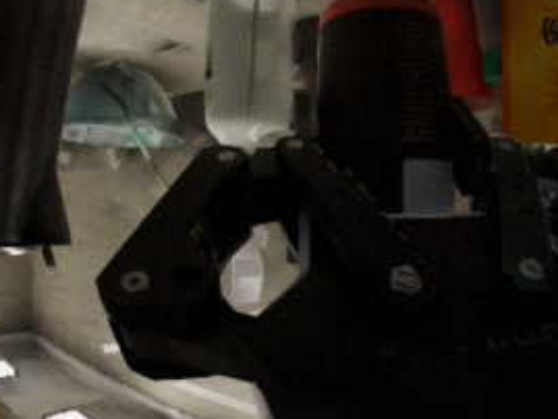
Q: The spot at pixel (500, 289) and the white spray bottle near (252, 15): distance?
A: 0.290 metres.
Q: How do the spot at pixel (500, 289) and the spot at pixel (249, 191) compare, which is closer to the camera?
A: The spot at pixel (500, 289).
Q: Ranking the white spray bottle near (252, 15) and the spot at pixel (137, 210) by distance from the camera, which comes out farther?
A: The spot at pixel (137, 210).
